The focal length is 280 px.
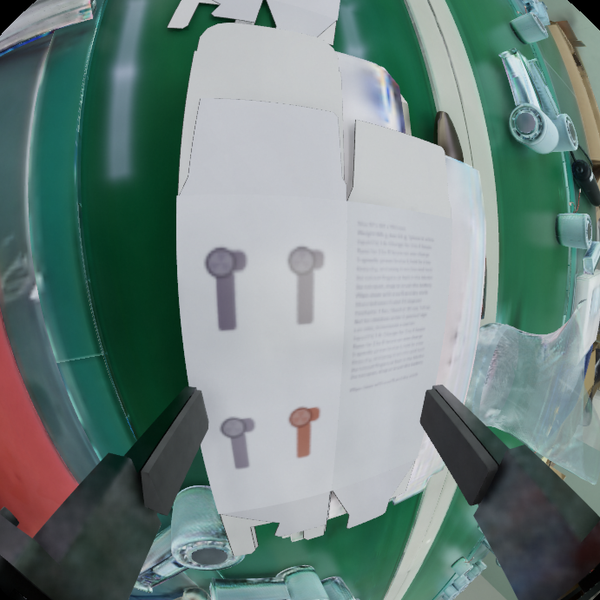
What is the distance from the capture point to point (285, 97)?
0.095 meters

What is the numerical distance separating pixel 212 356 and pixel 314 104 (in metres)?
0.112

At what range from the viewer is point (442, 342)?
145mm

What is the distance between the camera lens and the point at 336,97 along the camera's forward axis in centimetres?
10.2

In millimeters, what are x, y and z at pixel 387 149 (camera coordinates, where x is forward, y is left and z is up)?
(114, -40, 70)

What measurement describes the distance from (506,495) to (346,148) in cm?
13.4

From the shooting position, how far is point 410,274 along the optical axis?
0.128 metres

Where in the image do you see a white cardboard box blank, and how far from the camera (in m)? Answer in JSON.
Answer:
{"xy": [316, 364], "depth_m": 0.119}

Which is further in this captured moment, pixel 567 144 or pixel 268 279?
pixel 567 144

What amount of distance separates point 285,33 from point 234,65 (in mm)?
33

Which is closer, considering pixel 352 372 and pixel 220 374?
pixel 220 374

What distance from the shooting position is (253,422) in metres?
0.114

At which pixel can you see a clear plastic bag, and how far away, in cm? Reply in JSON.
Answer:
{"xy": [546, 419], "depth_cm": 16.8}

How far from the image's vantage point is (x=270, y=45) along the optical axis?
0.088 metres

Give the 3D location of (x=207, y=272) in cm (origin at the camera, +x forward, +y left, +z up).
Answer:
(9.8, 3.3, 1.0)

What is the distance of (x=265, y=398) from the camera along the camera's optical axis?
0.114m

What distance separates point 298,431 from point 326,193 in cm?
10.6

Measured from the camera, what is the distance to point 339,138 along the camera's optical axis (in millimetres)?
104

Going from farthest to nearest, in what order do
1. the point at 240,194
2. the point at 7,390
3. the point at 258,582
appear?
the point at 258,582
the point at 7,390
the point at 240,194

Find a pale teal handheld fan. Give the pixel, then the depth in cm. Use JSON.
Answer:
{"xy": [306, 598], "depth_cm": 20.7}
